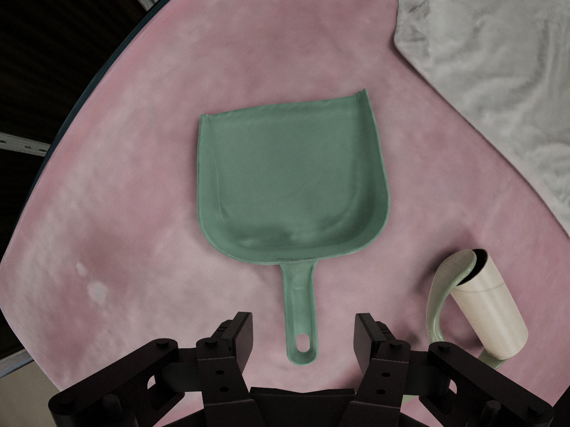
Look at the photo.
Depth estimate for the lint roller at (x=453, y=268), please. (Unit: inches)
7.7in
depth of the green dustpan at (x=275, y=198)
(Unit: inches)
8.9in
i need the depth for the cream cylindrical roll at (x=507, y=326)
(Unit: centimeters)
17.5cm
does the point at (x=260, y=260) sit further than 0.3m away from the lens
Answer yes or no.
No
